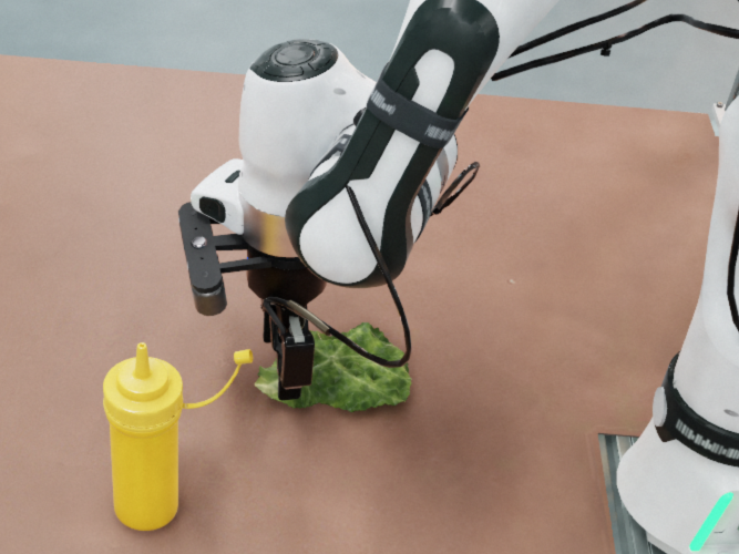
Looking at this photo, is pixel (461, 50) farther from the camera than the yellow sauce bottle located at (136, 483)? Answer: No.
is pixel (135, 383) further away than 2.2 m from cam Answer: No.
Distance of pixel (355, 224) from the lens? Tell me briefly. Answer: Approximately 0.94 m.
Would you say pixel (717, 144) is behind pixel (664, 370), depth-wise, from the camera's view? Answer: Yes.
